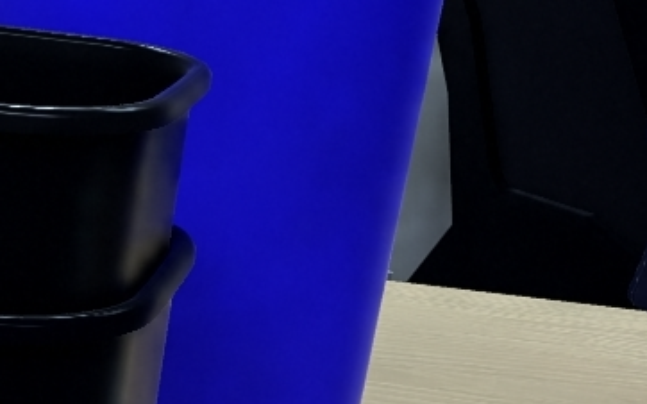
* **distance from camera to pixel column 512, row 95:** 194 centimeters
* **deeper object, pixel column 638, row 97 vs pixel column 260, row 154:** pixel column 638, row 97
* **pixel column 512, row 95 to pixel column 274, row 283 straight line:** 125 centimeters
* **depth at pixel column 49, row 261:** 48 centimeters
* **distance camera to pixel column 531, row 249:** 197 centimeters
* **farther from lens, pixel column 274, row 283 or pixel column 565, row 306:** pixel column 565, row 306
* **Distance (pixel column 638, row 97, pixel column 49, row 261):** 125 centimeters
